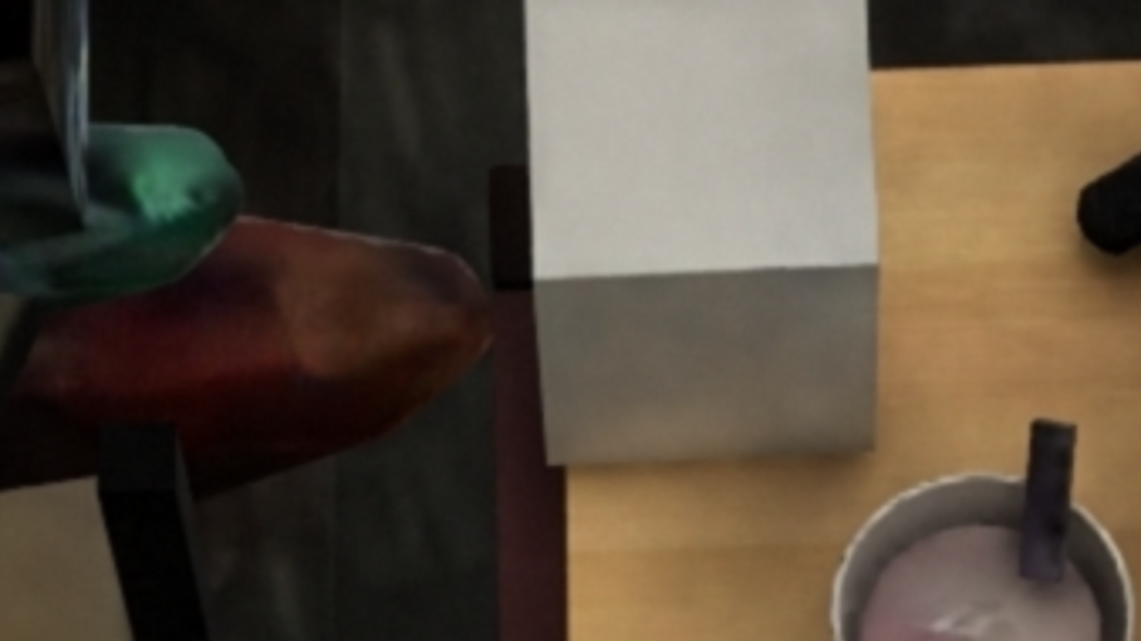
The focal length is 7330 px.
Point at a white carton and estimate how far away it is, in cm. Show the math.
Location: (713, 187)
Edge pixels: (530, 233), (877, 218)
Span in pixels = √((877 - 530)² + (233 - 218)²) = 347 px
True span ≈ 11.6 cm
Depth = focal length × true span / span in pixels = 7330 × 11.6 / 347 = 245.0 cm
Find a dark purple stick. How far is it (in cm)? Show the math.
Location: (1048, 538)
Edge pixels: (1041, 579), (1054, 421)
Span in pixels = √((1054 - 1041)² + (579 - 421)²) = 159 px
True span ≈ 5.4 cm
Depth = focal length × true span / span in pixels = 7330 × 5.4 / 159 = 248.9 cm
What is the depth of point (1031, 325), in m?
2.594
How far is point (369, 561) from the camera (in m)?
3.681
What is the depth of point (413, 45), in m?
3.795
